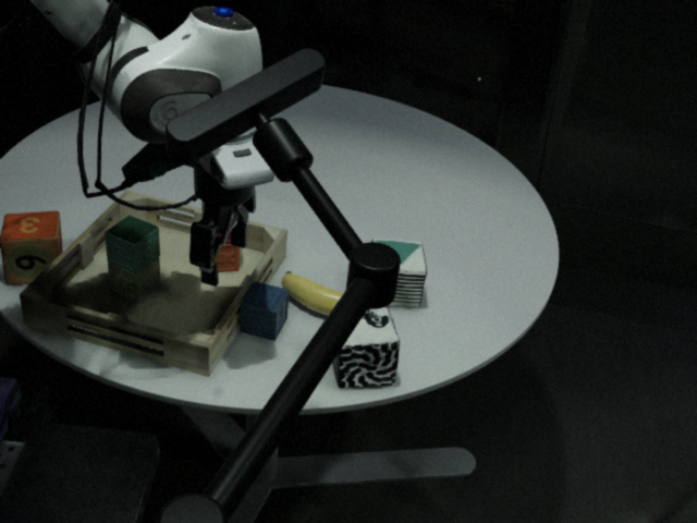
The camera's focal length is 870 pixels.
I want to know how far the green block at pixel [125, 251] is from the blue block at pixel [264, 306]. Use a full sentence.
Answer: Measured in 3D, the distance from the green block at pixel [125, 251] to the blue block at pixel [264, 306] is 0.21m.
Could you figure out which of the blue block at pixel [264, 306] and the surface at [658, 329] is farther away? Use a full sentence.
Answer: Of the blue block at pixel [264, 306] and the surface at [658, 329], the camera is farther from the surface at [658, 329].
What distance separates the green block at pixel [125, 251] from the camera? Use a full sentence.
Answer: Seen from the camera, the green block at pixel [125, 251] lies at a depth of 1.23m.
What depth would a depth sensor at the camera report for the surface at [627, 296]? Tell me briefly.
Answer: The scene depth at the surface at [627, 296] is 2.63m.
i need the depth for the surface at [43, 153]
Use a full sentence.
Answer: The surface at [43, 153] has a depth from the camera of 1.59m.
